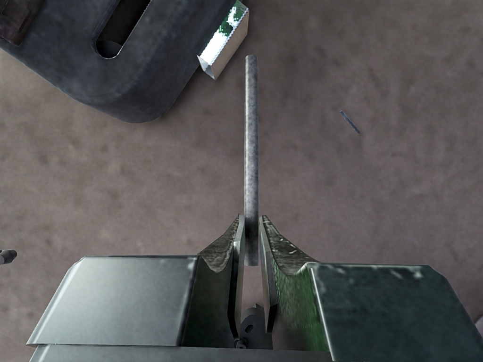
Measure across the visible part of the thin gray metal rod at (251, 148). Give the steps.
Real size ≈ 15.1 cm
Opposite edges: (251, 54), (251, 266)
Apparent size = 266 - 54 = 212 px
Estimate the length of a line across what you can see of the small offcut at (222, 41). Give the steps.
Real size ≈ 6.2 cm
Opposite edges: (203, 71), (246, 6)
Apparent size = sqrt((246 - 203)^2 + (71 - 6)^2) = 78 px
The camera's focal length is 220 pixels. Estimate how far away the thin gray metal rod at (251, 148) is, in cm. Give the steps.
Distance = focal length * real size / apparent size = 220 * 15.1 / 212 = 15.7 cm
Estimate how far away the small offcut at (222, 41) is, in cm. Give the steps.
Distance = focal length * real size / apparent size = 220 * 6.2 / 78 = 17.5 cm
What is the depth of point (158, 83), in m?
0.158
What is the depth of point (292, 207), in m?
0.228
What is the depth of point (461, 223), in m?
0.234
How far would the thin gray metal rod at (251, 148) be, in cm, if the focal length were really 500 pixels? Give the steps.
Distance = focal length * real size / apparent size = 500 * 15.1 / 212 = 35.6 cm
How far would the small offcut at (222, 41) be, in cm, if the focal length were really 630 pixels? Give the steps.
Distance = focal length * real size / apparent size = 630 * 6.2 / 78 = 50.1 cm
